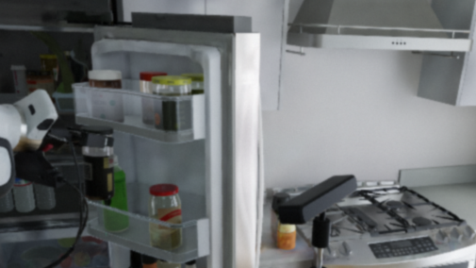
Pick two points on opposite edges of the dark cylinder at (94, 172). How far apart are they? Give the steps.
Real span ≈ 6.6 cm
Edges: (83, 173), (113, 172)
Span in pixels = √((113 − 83)² + (173 − 172)²) = 30 px
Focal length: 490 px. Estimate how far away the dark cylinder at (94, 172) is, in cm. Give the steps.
Depth = focal length × real span / span in pixels = 490 × 6.6 / 30 = 107.8 cm
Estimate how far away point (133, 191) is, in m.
1.426
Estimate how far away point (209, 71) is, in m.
1.072
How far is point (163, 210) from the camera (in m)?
1.176
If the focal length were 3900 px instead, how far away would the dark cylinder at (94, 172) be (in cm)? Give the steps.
Depth = focal length × real span / span in pixels = 3900 × 6.6 / 30 = 858.0 cm
